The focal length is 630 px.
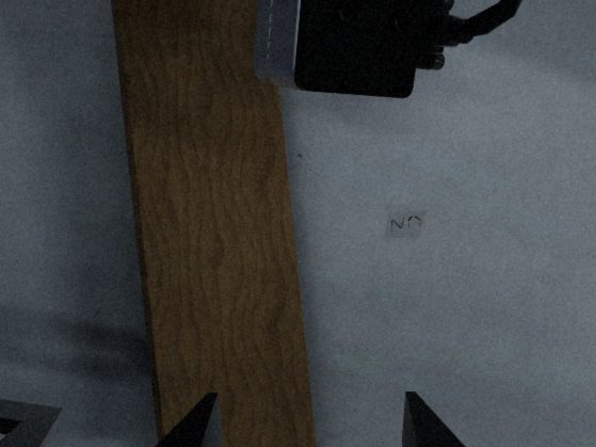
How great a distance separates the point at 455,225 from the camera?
318mm

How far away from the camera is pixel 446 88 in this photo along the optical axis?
12.68 inches

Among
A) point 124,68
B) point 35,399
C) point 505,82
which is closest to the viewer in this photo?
point 124,68

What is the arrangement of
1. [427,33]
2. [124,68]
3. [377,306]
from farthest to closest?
1. [377,306]
2. [124,68]
3. [427,33]

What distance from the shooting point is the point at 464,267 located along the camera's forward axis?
1.039ft

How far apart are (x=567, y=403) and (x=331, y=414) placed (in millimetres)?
128

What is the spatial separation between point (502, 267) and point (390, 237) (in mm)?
62

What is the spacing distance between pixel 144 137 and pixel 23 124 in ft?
0.237

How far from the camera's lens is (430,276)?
1.028 ft

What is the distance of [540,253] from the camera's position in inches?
12.77

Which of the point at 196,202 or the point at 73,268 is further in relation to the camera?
the point at 73,268

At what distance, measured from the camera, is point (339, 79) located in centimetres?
18.0

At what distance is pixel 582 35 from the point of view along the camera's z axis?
33.7 cm

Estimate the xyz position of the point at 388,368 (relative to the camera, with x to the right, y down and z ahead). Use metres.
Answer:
(0.045, 0.072, 0.306)

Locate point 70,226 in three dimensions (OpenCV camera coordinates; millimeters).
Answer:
(-102, 2, 287)

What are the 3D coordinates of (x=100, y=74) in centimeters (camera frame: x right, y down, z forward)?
(-9.0, -6.8, 29.4)

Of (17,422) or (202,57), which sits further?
(202,57)

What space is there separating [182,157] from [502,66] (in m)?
0.177

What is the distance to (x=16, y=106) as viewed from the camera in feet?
0.943

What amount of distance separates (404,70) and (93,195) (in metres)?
0.162

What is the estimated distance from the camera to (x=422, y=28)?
0.199 meters

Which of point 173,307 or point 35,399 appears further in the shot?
point 35,399

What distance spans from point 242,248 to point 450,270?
0.112m
